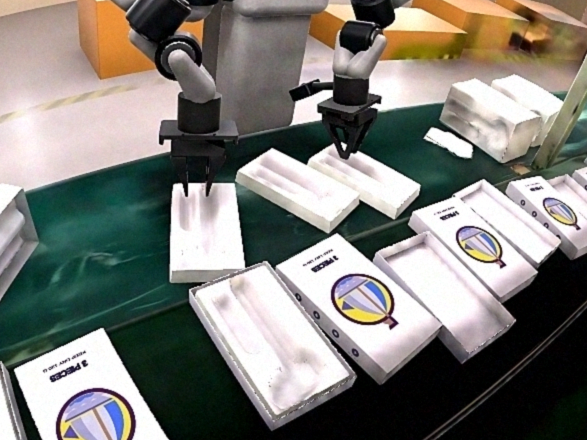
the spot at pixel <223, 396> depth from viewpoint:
45.1 centimeters
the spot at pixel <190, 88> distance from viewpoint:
53.4 centimeters
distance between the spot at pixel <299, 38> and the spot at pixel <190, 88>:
42.5 centimeters
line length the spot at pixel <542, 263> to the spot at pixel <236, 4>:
68.7 centimeters
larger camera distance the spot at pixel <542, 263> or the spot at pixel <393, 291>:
the spot at pixel <542, 263>
